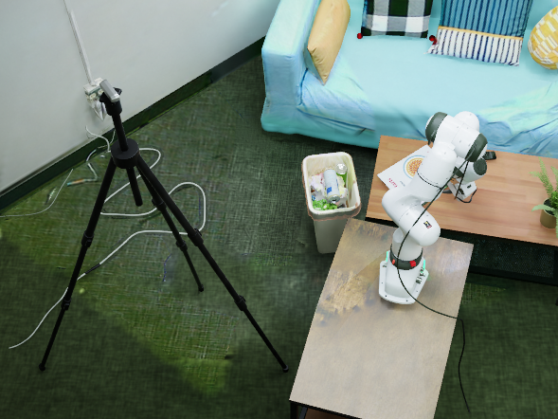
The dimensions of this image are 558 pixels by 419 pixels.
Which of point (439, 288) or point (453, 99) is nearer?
point (439, 288)

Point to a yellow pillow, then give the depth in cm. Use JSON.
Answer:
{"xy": [325, 39], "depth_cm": 406.5}

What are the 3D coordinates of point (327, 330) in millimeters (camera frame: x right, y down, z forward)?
(180, 450, 3247)

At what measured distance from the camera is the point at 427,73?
415.7 cm

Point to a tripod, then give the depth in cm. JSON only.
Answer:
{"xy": [125, 155], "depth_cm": 277.7}

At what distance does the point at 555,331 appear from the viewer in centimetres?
380.7

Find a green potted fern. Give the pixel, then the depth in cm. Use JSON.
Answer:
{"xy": [553, 208], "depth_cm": 351.0}

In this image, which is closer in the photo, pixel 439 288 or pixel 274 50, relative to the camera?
pixel 439 288

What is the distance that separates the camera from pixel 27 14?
3693 mm

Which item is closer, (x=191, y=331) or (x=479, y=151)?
(x=479, y=151)

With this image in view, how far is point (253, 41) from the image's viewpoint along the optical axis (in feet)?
15.754

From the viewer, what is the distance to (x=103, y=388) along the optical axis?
3761 mm

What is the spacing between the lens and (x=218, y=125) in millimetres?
4608

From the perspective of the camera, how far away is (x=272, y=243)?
13.628 feet

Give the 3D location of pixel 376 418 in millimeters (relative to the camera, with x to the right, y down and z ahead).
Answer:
(340, 728, 3038)

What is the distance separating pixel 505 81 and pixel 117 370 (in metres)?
2.223

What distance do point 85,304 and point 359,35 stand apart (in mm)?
1850

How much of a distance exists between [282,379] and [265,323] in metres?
0.282

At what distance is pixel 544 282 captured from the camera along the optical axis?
12.483 ft

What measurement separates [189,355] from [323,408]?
3.092 ft

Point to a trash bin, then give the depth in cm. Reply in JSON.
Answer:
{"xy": [333, 231], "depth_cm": 394.3}
